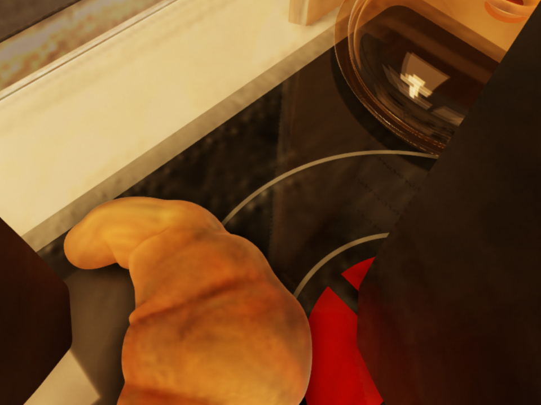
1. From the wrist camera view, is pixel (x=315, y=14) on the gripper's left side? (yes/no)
No.
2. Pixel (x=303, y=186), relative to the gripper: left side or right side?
Right.
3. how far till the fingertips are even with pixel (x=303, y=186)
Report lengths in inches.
1.3 in.
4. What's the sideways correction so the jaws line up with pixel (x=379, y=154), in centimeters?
Right: 4.1 cm.
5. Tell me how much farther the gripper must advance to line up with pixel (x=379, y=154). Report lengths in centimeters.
3.9 cm.
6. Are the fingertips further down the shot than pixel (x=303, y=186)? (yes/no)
Yes.
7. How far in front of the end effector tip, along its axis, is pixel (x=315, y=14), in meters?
0.074 m.
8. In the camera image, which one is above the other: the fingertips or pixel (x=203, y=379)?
The fingertips.
